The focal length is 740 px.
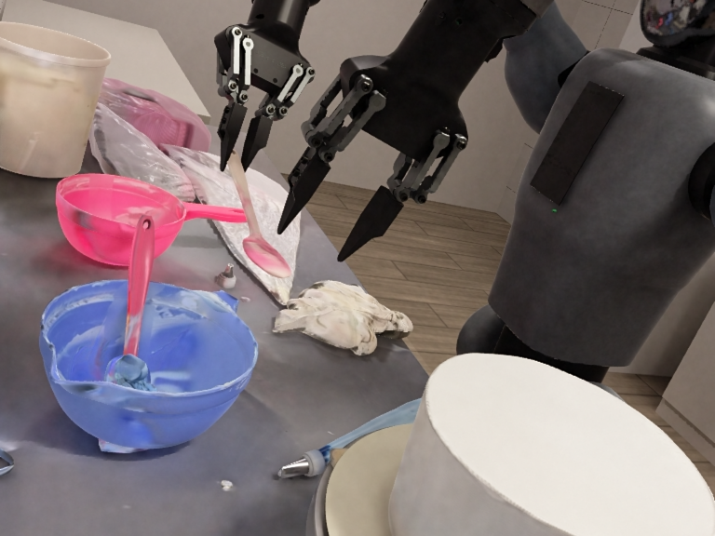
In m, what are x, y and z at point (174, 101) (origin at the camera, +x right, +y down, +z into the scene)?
(-0.371, -0.337, 1.503)

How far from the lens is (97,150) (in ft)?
4.16

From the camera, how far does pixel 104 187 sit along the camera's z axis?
105.7 centimetres

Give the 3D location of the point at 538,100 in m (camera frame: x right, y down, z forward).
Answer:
(0.257, -0.237, 1.050)

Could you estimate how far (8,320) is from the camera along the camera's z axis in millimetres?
802

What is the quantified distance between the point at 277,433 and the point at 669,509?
1.368 feet

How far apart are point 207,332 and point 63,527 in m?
0.25

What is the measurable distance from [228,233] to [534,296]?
49.6 centimetres

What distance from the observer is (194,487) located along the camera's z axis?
66.1cm

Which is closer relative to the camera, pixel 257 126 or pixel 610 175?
pixel 257 126

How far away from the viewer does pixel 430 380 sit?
51.0 cm

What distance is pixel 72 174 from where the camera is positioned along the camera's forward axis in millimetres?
1219

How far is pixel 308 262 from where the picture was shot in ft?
3.93

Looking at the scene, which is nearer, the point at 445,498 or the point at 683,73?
the point at 445,498

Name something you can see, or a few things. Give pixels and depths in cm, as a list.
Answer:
- spoon (273, 263): 52.6 cm
- pink spatula (126, 368): 69.0 cm
- pink bowl (103, 226): 92.1 cm
- crumpled white cloth (348, 312): 100.8 cm

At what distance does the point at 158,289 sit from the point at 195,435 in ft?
0.57

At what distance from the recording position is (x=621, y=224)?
2.747 feet

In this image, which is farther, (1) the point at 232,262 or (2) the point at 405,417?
(1) the point at 232,262
